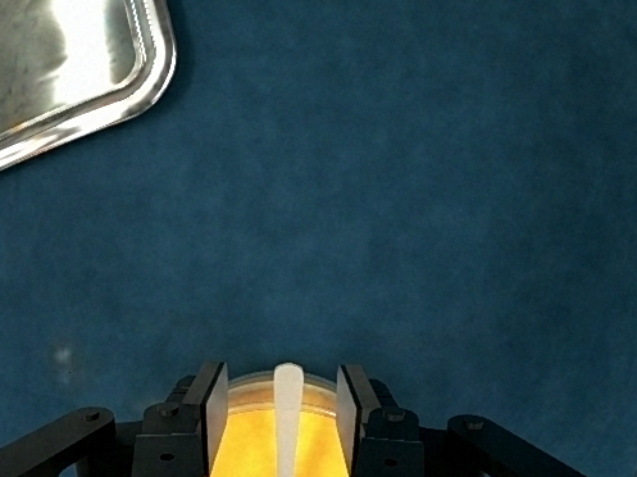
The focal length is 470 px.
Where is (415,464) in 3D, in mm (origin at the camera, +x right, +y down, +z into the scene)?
(18, 39, 74)

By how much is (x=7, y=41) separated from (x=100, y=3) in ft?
0.211

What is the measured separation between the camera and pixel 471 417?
0.101 meters

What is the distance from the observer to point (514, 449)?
3.43 inches

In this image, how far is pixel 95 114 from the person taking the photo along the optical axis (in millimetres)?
218

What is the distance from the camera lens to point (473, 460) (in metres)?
0.090

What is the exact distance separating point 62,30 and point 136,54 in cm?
5.2

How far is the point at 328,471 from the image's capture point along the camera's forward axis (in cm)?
21.8

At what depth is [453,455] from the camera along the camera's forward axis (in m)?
0.095

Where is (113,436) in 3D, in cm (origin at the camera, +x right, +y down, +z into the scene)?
(-4.7, 4.5, 9.4)

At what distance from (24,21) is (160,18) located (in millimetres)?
94

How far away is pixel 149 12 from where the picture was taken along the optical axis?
0.710ft

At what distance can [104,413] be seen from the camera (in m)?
0.096

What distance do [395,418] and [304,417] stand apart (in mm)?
124
